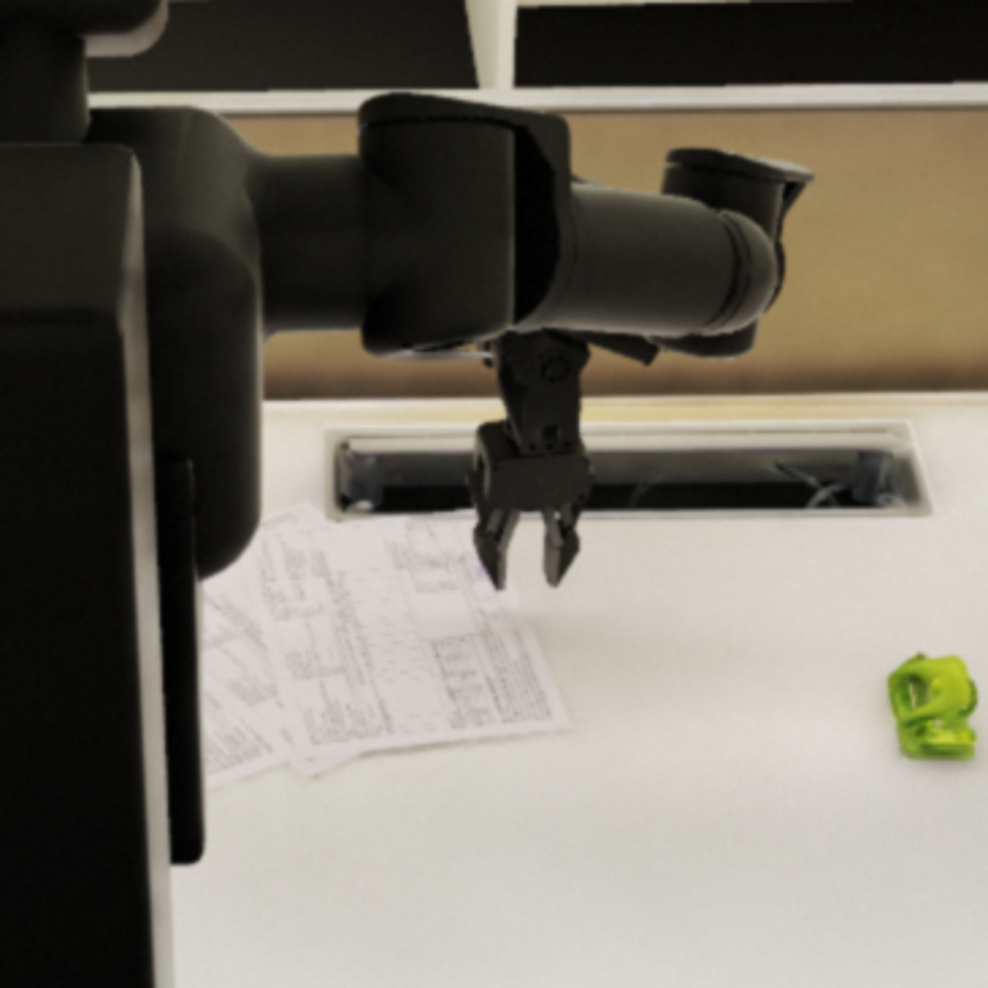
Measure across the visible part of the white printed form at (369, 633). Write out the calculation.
Actual size ≈ 21.1 cm
Endpoints: (265, 646), (527, 616)
Apparent size = √((527 - 265)² + (646 - 616)²) = 264 px
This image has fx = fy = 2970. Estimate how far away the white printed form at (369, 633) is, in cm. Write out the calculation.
Depth = focal length × actual size / apparent size = 2970 × 21.1 / 264 = 237.4 cm
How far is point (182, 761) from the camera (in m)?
1.706
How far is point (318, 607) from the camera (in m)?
2.369
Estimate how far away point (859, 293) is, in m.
2.562
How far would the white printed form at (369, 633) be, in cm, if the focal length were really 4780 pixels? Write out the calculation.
Depth = focal length × actual size / apparent size = 4780 × 21.1 / 264 = 382.0 cm
